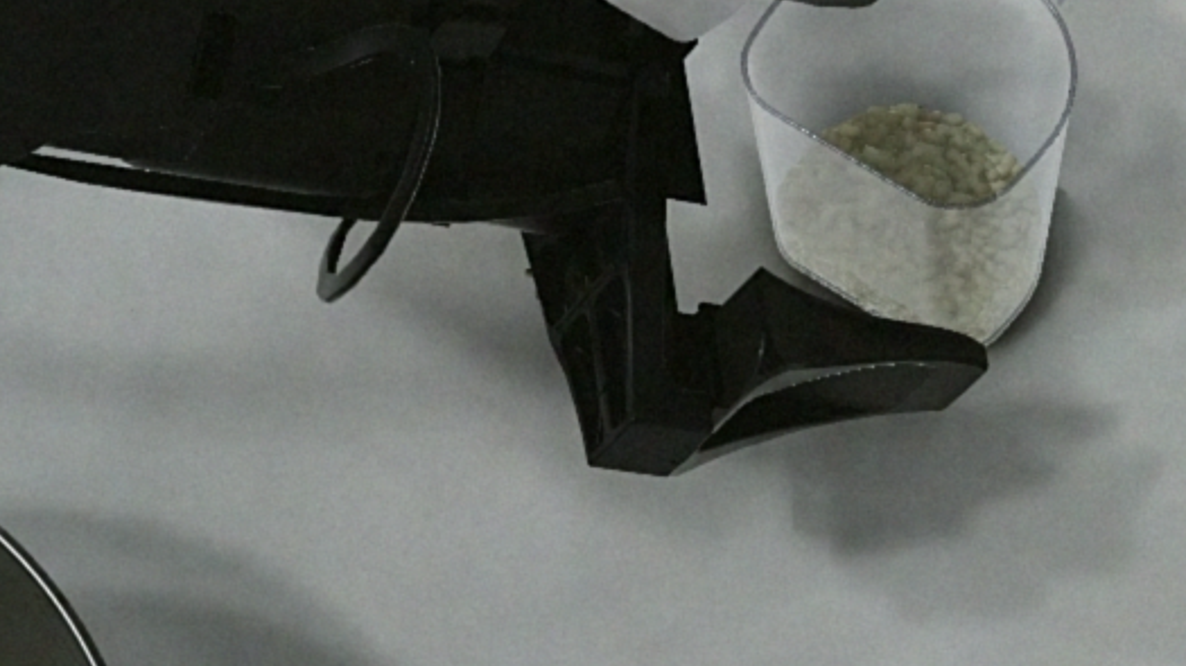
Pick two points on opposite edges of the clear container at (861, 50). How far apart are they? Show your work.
Physical size ≈ 7.4 cm
Opposite edges: (743, 76), (1063, 138)
Size in pixels = √((1063 − 743)² + (138 − 76)²) = 326 px
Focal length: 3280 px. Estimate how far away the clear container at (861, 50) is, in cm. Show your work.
Distance from the camera = focal length × physical size / size in pixels = 3280 × 7.4 / 326 = 74.5 cm
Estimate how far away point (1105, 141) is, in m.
0.792
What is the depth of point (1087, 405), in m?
0.759
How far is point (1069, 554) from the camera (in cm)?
74.1
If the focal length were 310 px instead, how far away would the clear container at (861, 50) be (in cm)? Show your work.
Distance from the camera = focal length × physical size / size in pixels = 310 × 7.4 / 326 = 7.0 cm
